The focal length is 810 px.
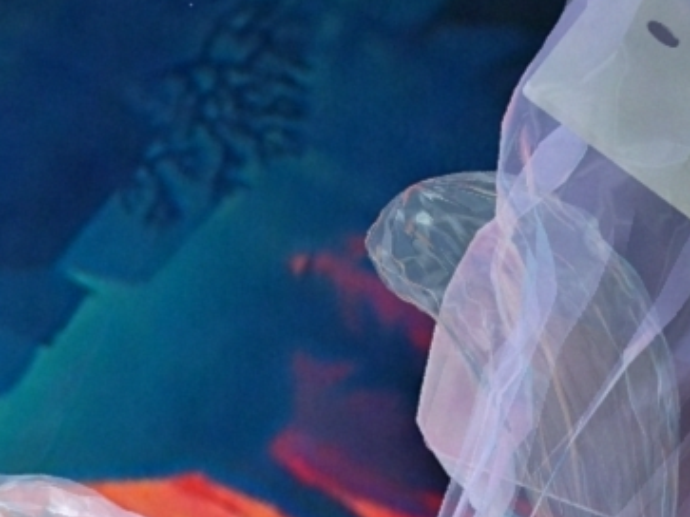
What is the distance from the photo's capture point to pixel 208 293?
0.734ft

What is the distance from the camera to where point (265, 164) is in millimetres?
232

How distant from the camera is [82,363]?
22.2cm

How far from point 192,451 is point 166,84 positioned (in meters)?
0.104

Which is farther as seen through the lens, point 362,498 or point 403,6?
point 403,6

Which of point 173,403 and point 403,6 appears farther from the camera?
point 403,6

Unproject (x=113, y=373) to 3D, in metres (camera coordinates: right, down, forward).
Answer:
(-0.063, 0.031, 0.220)

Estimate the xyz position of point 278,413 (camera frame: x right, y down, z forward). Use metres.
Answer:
(-0.018, 0.041, 0.215)

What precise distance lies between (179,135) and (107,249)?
0.038 metres

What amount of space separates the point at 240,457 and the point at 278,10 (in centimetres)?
12.7

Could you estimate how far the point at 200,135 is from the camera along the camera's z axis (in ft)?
0.771

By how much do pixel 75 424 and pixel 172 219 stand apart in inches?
2.43

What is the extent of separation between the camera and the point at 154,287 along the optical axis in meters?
0.225

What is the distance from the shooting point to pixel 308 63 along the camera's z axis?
238 mm

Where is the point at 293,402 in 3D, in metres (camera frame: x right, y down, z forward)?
(-0.014, 0.038, 0.215)

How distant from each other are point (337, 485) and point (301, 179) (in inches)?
3.32

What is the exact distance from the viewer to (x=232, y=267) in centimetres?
22.5

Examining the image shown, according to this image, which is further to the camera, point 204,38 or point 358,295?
point 204,38

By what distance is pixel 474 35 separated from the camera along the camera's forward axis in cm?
23.6

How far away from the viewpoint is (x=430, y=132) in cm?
23.0
